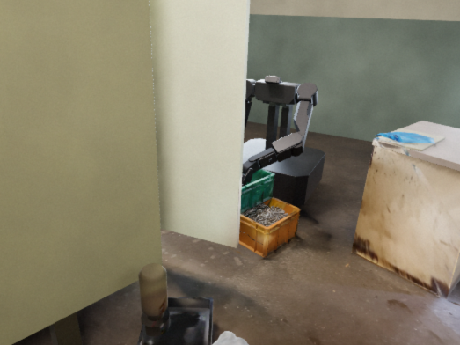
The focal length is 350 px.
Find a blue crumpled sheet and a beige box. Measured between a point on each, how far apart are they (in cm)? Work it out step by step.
Blue crumpled sheet: at (413, 137), depth ~ 159.1 cm
Beige box: at (413, 224), depth ~ 157.0 cm
Gap across the image ~ 39.9 cm
Depth gap = 159.1 - 157.0 = 2.1 cm
Total distance = sqrt(gap across the image**2 + depth gap**2) = sqrt(39.9**2 + 2.1**2) = 40.0 cm
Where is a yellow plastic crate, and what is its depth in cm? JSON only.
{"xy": [266, 237], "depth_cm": 174.0}
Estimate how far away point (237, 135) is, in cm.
123.5
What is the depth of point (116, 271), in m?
1.166
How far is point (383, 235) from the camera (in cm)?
169.3
